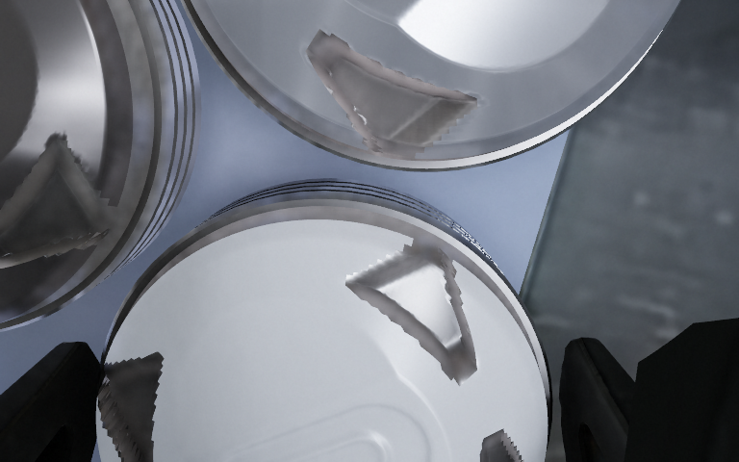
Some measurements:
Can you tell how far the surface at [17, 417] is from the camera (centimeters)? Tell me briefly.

The estimated depth of the surface at [17, 417] from the camera is 9.1 centimeters.

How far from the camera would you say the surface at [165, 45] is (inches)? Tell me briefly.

Seen from the camera, the surface at [165, 45] lies at a depth of 3.8 inches.

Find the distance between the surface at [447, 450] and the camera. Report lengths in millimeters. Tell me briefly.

Seen from the camera, the surface at [447, 450] lies at a depth of 88 millimeters.

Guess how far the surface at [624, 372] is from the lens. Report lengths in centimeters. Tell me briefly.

The surface at [624, 372] has a depth from the camera of 10.1 centimeters.

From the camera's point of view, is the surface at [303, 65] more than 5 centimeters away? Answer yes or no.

Yes.

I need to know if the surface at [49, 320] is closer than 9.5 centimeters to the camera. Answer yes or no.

No.

